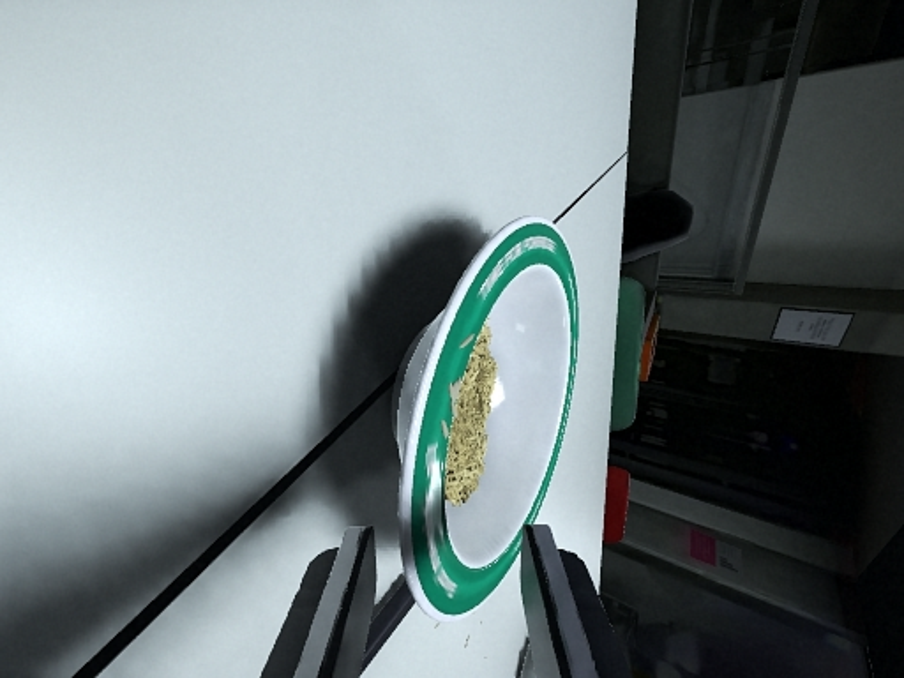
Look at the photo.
EE-frame delta to point 438,301: 1 cm to the left, 5 cm up, 9 cm forward
point 399,322 vs the dry food seen at 456,481 nearest fingers: The dry food seen at 456,481
claw tip to point 212,442 distance: 7 cm
